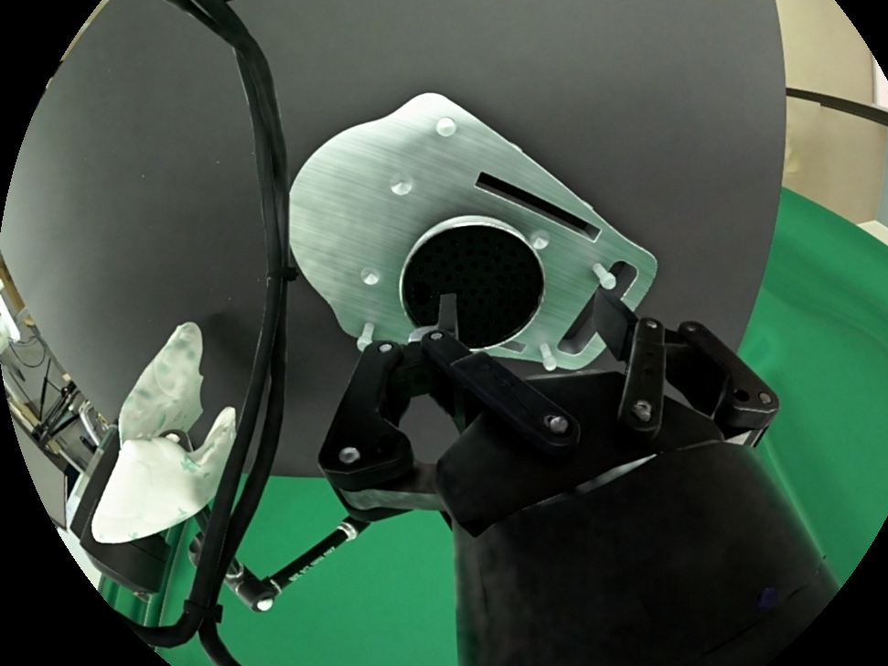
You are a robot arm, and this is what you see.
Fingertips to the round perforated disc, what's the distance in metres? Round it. 0.03 metres
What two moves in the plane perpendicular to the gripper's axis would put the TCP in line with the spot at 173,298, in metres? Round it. 0.34 metres left; 0.03 metres down
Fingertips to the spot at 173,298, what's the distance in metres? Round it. 0.35 metres
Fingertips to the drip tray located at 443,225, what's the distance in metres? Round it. 0.06 metres
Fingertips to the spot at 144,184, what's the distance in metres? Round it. 0.34 metres
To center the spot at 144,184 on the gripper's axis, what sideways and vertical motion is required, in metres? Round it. 0.32 metres left; 0.09 metres up
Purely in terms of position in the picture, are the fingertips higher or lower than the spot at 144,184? lower
